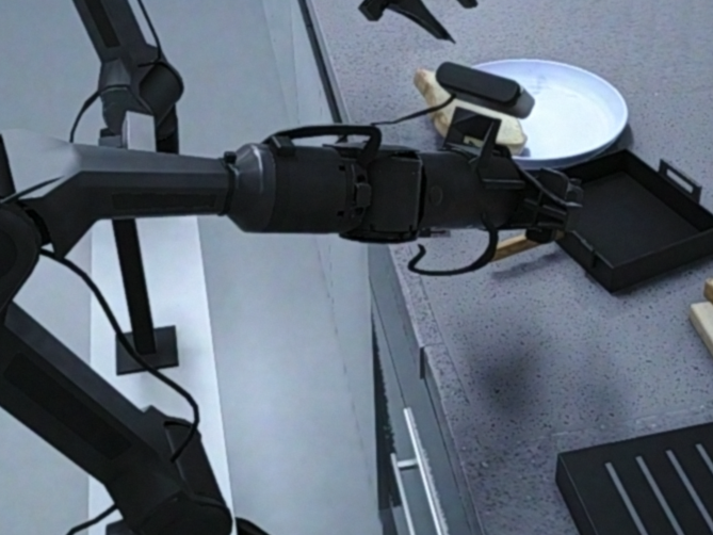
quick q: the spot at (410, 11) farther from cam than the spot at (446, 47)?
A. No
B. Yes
A.
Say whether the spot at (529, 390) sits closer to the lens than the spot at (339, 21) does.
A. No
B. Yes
B.
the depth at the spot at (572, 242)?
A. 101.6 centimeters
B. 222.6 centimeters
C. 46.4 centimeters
A.
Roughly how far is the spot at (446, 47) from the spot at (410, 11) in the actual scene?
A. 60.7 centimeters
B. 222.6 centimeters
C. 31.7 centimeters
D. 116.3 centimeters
C.
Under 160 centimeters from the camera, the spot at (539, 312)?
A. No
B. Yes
B.
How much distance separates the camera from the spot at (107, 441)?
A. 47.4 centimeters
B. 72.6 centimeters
B.
